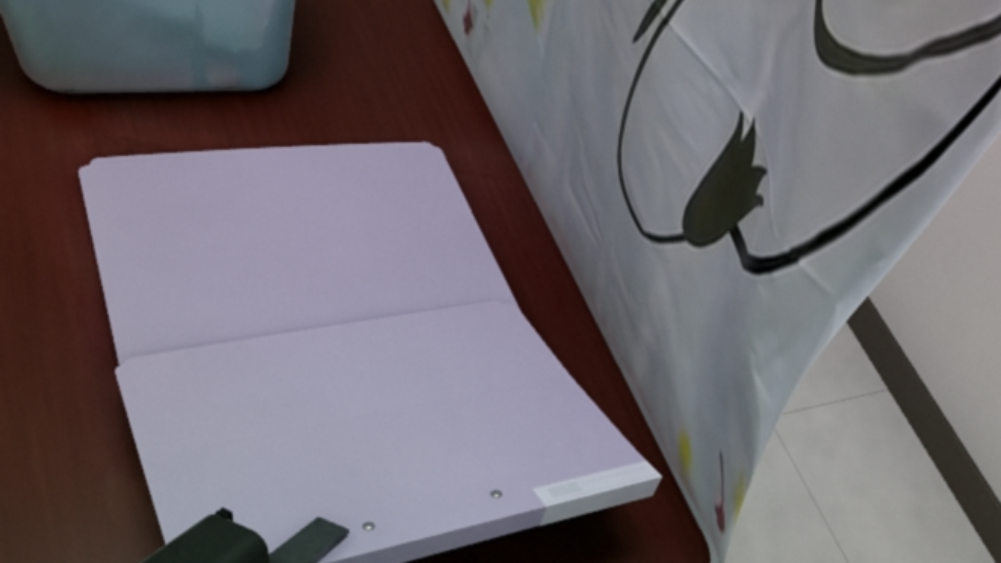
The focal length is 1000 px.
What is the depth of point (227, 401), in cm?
70.6
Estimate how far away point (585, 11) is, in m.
0.795
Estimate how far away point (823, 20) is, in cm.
52.1
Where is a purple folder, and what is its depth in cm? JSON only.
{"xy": [362, 403], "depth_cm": 72.7}
